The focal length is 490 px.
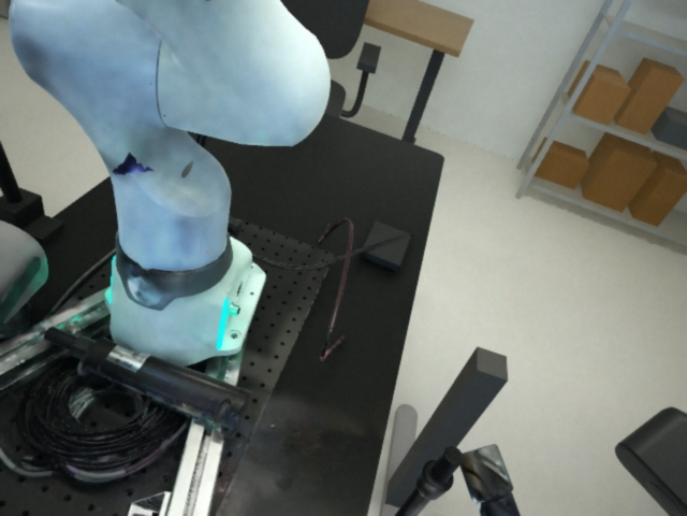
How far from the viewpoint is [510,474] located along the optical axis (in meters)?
1.47

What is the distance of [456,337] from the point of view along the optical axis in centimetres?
185.1

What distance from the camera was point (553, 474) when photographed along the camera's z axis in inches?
59.22

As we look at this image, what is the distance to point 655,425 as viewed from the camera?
22.9cm

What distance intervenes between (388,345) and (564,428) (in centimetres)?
118.8

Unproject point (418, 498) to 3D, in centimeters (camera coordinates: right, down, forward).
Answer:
(6.5, 20.9, 43.0)

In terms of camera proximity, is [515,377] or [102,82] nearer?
[102,82]

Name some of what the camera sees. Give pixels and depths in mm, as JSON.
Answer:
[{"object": "black cylinder", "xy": [174, 391], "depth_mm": 529}, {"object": "grey cable", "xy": [123, 479], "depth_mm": 513}]

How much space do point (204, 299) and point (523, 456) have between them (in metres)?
1.34

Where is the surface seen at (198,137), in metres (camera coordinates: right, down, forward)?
(-0.155, -0.129, 0.527)

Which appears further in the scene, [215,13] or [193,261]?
[193,261]

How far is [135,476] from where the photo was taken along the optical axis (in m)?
0.52

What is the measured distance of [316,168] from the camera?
1.12 m

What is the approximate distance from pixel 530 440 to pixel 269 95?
154.2 cm

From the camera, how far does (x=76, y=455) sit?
0.49 m

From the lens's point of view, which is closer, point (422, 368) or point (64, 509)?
point (64, 509)

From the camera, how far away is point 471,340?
1857mm

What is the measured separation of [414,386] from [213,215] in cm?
128.9
